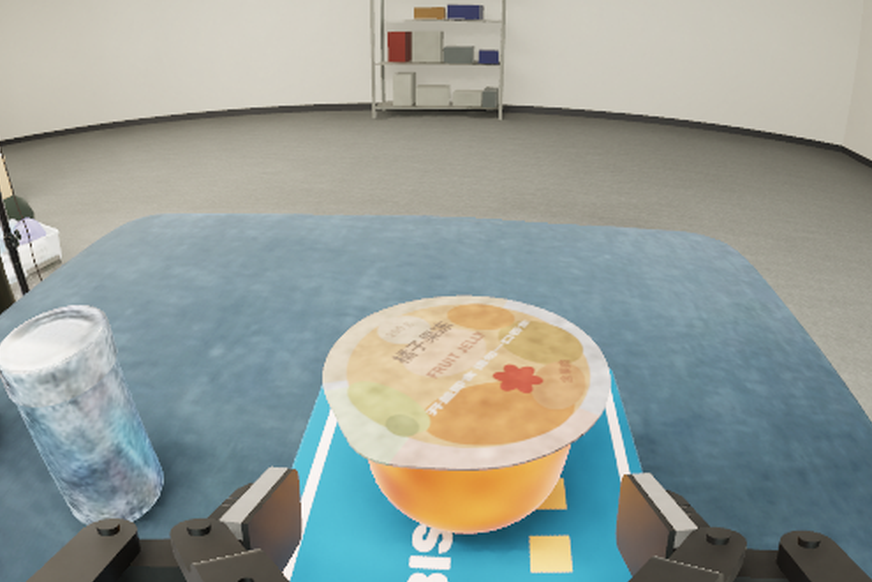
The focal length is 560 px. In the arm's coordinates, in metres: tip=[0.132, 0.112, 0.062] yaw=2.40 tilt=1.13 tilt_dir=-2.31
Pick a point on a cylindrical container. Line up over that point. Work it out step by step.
Cylindrical container: pixel (74, 432)
Where the gripper would land: (457, 576)
Gap right in the image ~ -0.163 m
Gap up in the image ~ 0.039 m
Image right, in the arm's axes = (cos(yaw), sin(yaw)) = (cos(2.40), sin(2.40)) = (-0.737, 0.675)
Image up, in the arm's axes = (-sin(yaw), cos(yaw)) = (-0.675, -0.737)
Move = gap right * image right + gap up * image up = -0.163 * (-0.737, 0.675) + 0.039 * (-0.675, -0.737) = (0.094, -0.139) m
Target = tip + move = (0.132, 0.112) + (0.094, -0.139) = (0.226, -0.027) m
Length of the move = sqrt(0.094**2 + (-0.139)**2) = 0.168 m
Lined up before the move (within 0.02 m)? 0.168 >= 0.02, so no
